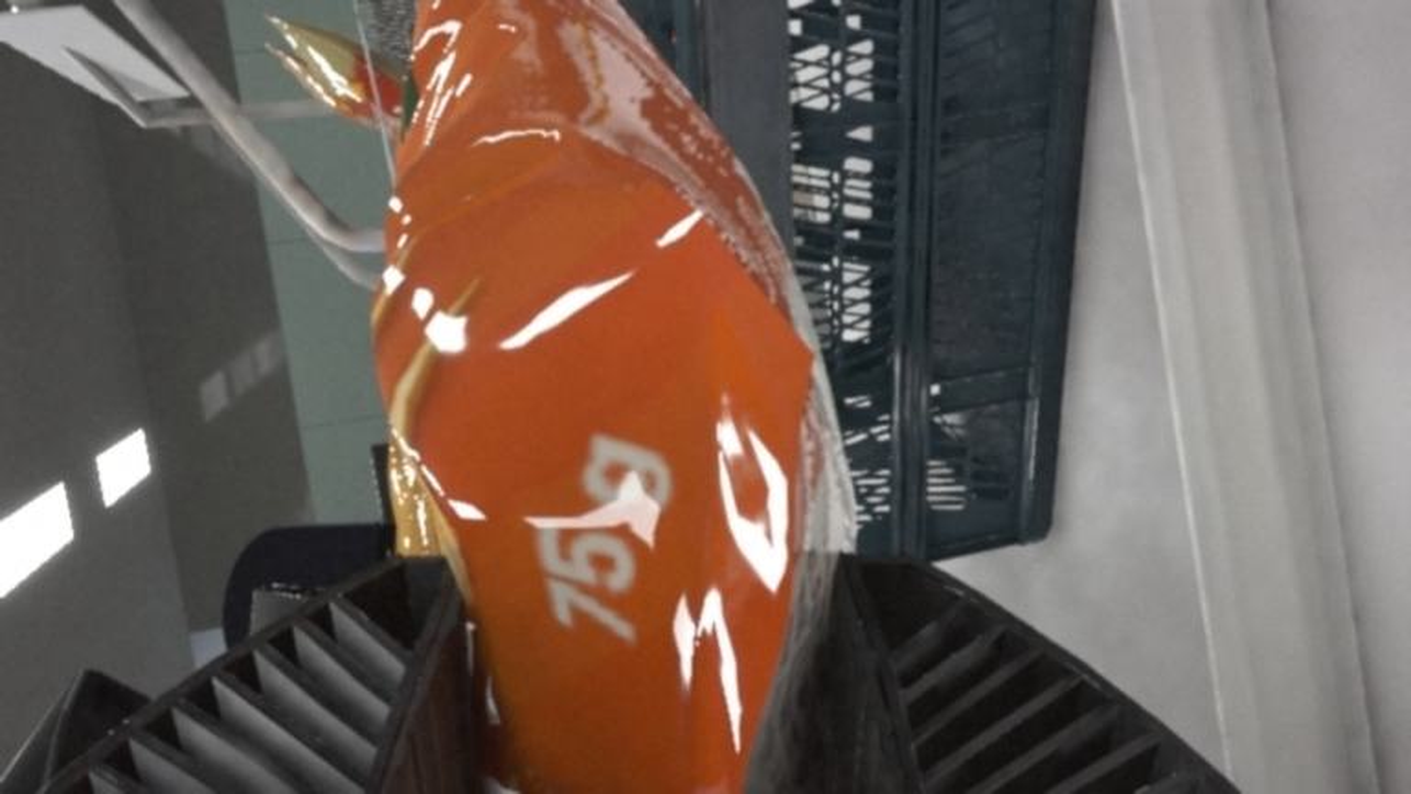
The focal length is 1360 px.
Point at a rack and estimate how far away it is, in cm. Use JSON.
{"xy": [100, 67], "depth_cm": 155.2}
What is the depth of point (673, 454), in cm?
8.2
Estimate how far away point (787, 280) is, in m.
0.141
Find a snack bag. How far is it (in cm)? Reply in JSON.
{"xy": [326, 46], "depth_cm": 134.4}
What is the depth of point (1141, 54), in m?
0.423
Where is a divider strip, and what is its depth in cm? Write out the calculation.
Pixel: (1264, 357)
Endpoints: (1172, 407), (1320, 386)
Size in the image = √((1320 − 1172)² + (407 − 386)²) = 149 px
True size ≈ 4.7 cm
Depth = focal length × true size ÷ size in the image = 1360 × 4.7 ÷ 149 = 42.9 cm
